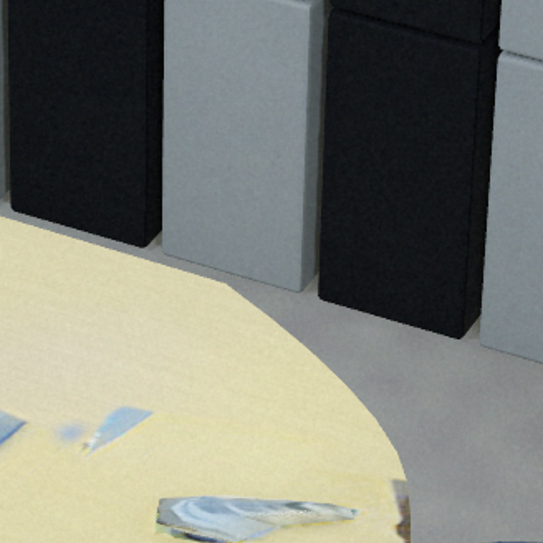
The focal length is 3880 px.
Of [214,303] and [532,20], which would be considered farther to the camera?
[532,20]

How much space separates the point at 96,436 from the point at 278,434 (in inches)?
6.23

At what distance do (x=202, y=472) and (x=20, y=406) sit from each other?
18.5 cm

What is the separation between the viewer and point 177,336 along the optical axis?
349.1cm

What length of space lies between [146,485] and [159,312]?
26.2cm

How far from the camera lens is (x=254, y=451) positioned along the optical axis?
3.351 m

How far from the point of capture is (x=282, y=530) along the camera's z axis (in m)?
3.259

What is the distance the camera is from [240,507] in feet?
10.672

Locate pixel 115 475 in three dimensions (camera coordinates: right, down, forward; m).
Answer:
(-0.134, 0.175, 3.316)

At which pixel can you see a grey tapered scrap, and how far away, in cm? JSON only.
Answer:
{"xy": [204, 522], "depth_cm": 323.7}

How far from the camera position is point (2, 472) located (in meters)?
3.316

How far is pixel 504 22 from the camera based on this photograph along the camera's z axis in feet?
14.887

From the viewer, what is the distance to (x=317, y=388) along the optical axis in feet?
11.255

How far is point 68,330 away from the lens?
349.5 centimetres

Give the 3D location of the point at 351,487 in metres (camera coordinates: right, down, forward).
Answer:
(0.068, 0.184, 3.311)

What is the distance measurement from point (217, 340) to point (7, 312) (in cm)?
19.5
